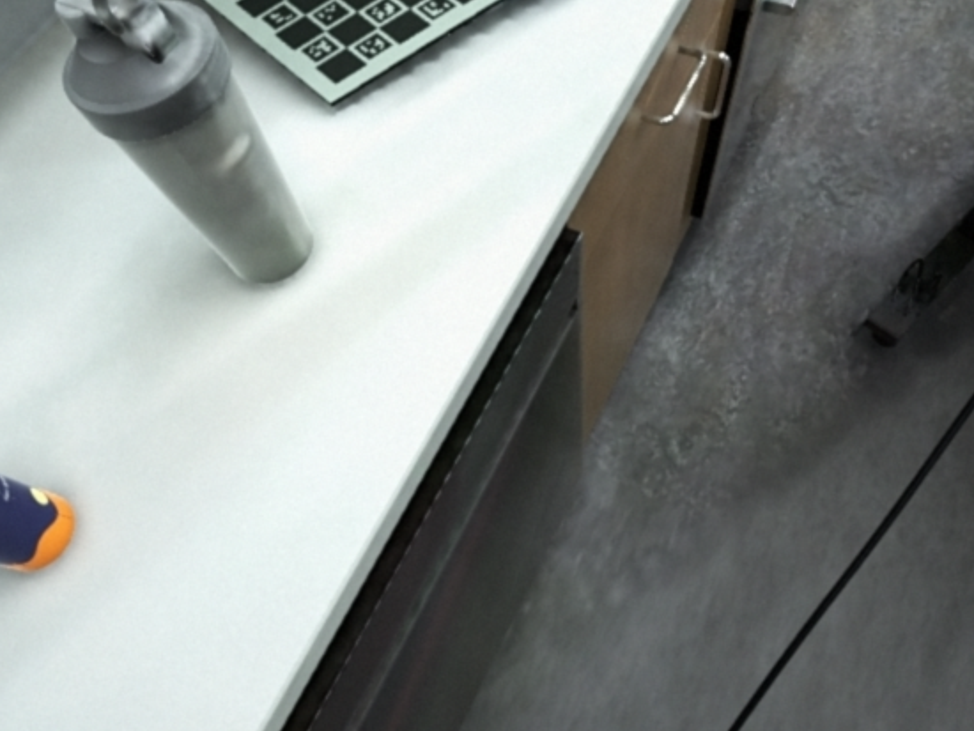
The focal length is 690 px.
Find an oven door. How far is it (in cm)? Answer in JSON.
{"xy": [753, 71], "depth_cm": 118.1}
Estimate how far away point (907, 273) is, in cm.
128.4
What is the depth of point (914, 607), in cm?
114.0
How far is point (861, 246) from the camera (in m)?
1.44
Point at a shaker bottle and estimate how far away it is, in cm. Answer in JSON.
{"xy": [169, 105], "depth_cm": 37.0}
